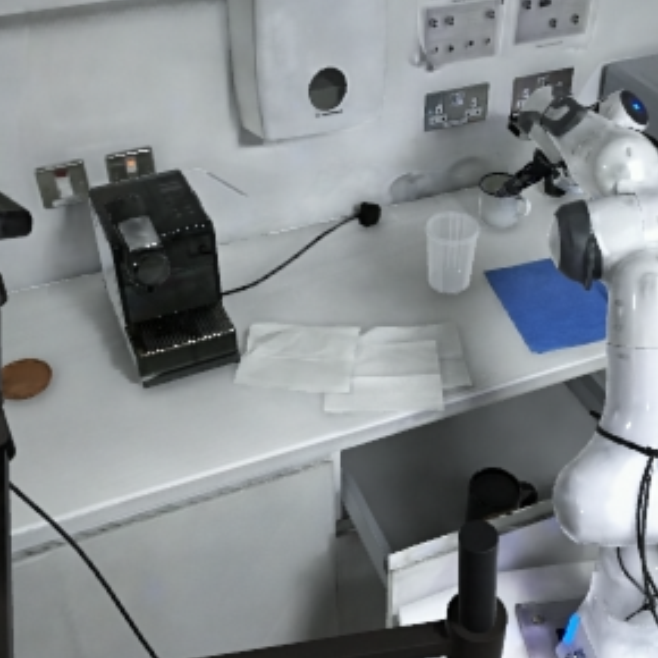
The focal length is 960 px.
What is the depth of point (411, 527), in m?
1.622
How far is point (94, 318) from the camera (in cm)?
175.8
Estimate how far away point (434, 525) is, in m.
1.626
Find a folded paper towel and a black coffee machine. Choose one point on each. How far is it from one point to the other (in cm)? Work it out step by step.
Folded paper towel: pixel (407, 382), depth ~ 161.3 cm
Black coffee machine: pixel (150, 262), depth ~ 151.4 cm
Difference across the image ~ 45.8 cm
Depth difference = 161.3 - 151.4 = 9.9 cm
Straight-line distance = sqrt(difference across the image**2 + depth difference**2) = sqrt(45.8**2 + 9.9**2) = 46.9 cm
